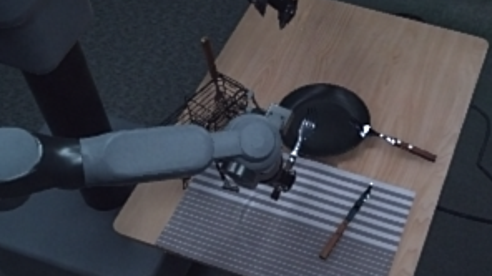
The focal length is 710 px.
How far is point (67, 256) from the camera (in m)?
1.760
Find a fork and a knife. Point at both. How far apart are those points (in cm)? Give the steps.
Fork: at (423, 152), depth ≈ 152.1 cm
Knife: at (334, 240), depth ≈ 139.7 cm
Difference in the image plane ≈ 26.0 cm
Depth difference = 152.1 - 139.7 = 12.4 cm
Straight-line distance = √(difference in the image plane² + depth difference²) = √(26.0² + 12.4²) = 28.8 cm
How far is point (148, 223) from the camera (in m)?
1.421
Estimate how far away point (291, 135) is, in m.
1.546
